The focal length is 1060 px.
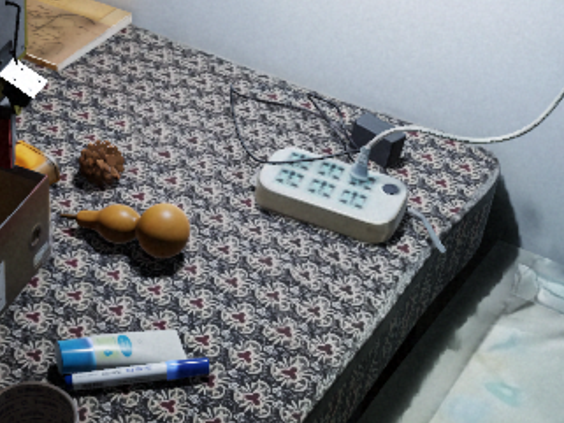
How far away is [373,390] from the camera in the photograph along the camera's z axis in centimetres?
149.6

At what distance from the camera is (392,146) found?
1273 mm

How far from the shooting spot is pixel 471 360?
1216 mm

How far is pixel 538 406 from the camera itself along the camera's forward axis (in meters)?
1.171

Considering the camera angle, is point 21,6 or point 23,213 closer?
point 21,6

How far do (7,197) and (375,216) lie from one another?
39.3 cm

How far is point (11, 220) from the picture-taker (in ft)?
3.259

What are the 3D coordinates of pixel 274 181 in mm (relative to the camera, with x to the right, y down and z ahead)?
(-8, -34, 1202)

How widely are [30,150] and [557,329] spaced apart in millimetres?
651

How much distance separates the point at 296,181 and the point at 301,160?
30 mm

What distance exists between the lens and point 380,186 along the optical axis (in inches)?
47.73

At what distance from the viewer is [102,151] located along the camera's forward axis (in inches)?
47.15

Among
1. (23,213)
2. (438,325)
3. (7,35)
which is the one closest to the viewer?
(7,35)

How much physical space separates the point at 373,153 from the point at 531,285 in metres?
0.252

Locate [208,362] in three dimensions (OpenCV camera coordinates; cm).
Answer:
(-6.9, 14.2, 99.2)

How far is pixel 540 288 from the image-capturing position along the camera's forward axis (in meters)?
1.308

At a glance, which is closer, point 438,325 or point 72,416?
point 72,416
